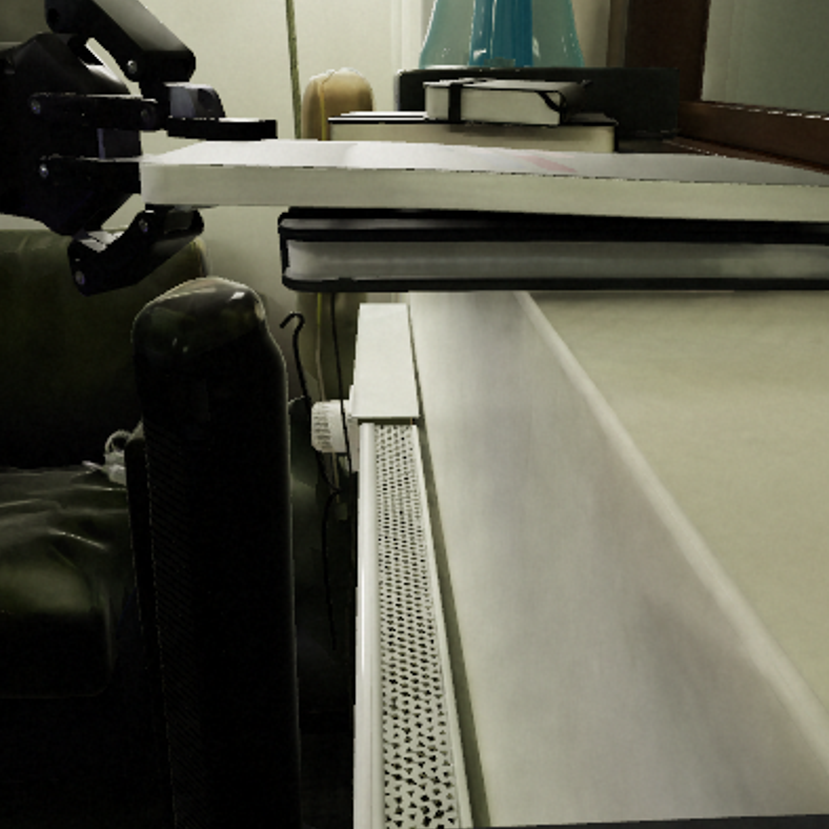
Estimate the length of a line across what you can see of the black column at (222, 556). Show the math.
Real size ≈ 16.3 cm
Edge pixels: (153, 563), (292, 551)
Apparent size = √((292 - 153)² + (563 - 551)²) = 140 px
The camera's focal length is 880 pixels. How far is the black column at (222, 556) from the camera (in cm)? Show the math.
Depth = focal length × real size / apparent size = 880 × 16.3 / 140 = 102.5 cm
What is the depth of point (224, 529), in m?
0.992
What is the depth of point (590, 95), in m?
0.536
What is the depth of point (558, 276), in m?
0.251
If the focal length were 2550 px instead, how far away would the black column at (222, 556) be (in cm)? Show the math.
Depth = focal length × real size / apparent size = 2550 × 16.3 / 140 = 296.9 cm
